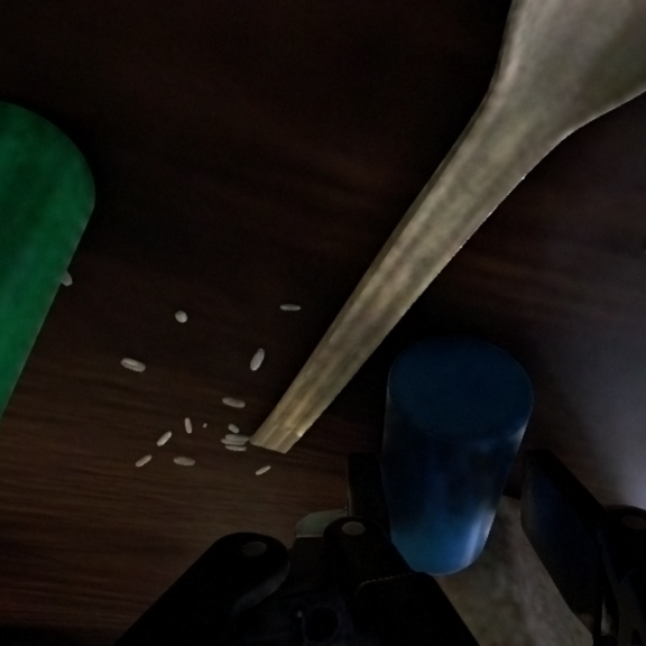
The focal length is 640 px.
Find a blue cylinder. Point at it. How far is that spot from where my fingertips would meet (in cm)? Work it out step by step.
Where the fingertips would meet: at (445, 482), depth ≈ 16.6 cm
Blue cylinder: at (469, 418), depth ≈ 12.7 cm
Ahead = object depth - fingertip depth = 12.7 - 16.6 = -3.9 cm
Right of the fingertips ≈ -0.3 cm
Down from the fingertips ≈ -2.2 cm
Total distance = √(ahead² + right² + down²) = √((-3.9)² + (-0.3)² + (-2.2)²) = 4.5 cm
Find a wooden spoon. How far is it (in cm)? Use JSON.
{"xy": [551, 54], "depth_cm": 9.6}
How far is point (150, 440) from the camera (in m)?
0.174
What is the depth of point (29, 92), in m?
0.104
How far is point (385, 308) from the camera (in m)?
0.131
